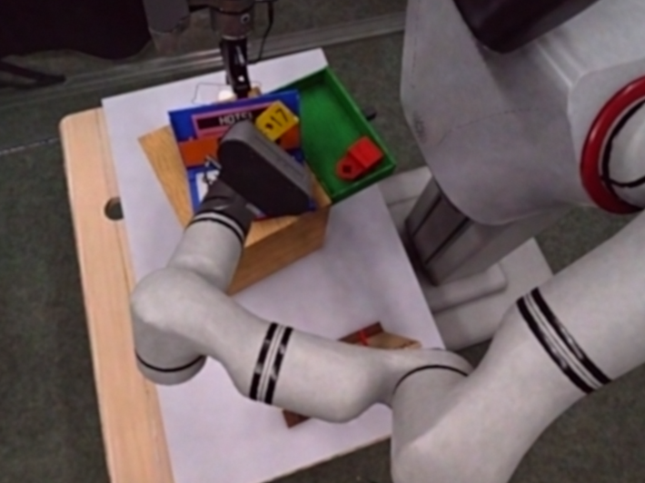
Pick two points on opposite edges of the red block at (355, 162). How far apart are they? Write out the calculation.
Real size ≈ 7.8 cm
Edge pixels: (338, 176), (376, 146)
Size in the image = √((376 - 338)² + (176 - 146)²) = 48 px
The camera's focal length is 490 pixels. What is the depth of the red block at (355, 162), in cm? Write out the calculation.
Depth = focal length × real size / size in the image = 490 × 7.8 / 48 = 79.6 cm
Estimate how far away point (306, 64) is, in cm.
109.5
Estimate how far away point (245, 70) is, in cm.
67.9
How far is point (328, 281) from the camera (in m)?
0.908
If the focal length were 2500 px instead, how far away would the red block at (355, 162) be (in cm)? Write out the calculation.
Depth = focal length × real size / size in the image = 2500 × 7.8 / 48 = 406.2 cm
